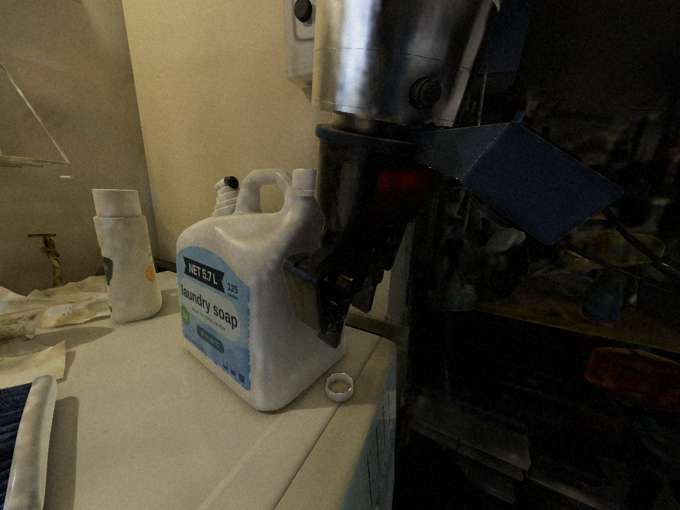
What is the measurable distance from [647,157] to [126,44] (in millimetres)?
1875

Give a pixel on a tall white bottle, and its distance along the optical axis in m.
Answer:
[123, 279], 0.406 m

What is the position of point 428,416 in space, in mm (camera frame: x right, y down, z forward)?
(277, 505, 742)

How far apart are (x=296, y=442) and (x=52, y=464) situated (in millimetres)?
205

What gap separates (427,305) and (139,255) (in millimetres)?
679

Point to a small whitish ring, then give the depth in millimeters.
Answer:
(339, 388), 290 millimeters

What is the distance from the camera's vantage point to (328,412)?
0.259m

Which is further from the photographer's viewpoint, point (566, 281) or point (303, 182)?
point (566, 281)

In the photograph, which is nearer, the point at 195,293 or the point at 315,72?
the point at 315,72

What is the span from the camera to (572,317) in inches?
25.55

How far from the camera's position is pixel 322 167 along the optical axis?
0.467ft

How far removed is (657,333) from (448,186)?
2.071 feet

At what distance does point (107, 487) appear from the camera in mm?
189

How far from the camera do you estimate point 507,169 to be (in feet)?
0.243

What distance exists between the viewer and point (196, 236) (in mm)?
271

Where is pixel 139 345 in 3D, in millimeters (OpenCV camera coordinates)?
(-302, 137, 359)

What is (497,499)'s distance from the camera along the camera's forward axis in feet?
2.515

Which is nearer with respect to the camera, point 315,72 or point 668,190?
point 315,72

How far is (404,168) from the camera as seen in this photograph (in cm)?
12.6
